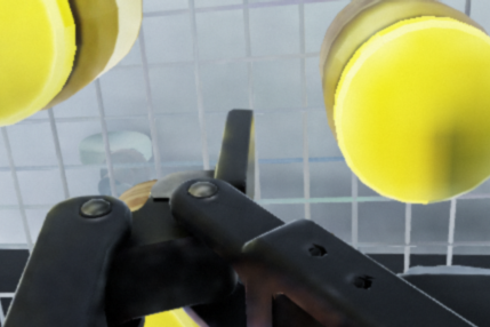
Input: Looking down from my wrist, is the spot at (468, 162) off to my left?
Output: no
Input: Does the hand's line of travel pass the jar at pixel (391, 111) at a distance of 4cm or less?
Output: yes
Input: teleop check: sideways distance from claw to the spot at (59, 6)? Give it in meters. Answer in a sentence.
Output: Taken left-right from the claw, the spot at (59, 6) is located 0.109m to the left.
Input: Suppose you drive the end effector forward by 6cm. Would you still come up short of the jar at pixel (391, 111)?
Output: no
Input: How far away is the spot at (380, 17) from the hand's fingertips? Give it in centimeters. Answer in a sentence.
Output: The straight-line distance between the gripper tips and the spot at (380, 17) is 7.5cm.
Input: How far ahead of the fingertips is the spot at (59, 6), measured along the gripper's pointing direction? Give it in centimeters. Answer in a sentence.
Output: To be level with the spot at (59, 6), the gripper must still advance 5.3cm.
